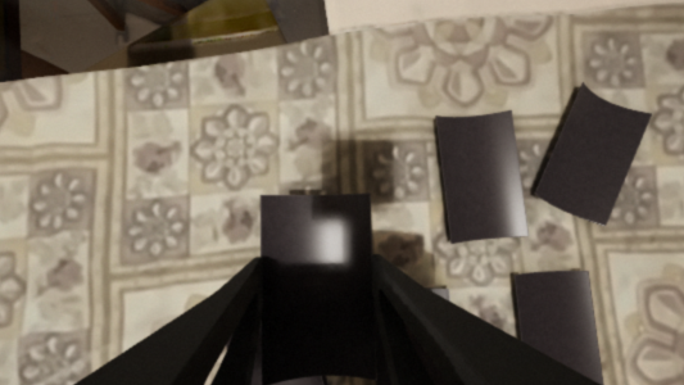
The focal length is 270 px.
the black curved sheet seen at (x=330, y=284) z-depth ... 12 cm
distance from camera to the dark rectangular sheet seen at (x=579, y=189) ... 19 cm
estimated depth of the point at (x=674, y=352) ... 19 cm
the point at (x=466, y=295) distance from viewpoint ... 18 cm
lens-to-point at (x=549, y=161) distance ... 19 cm
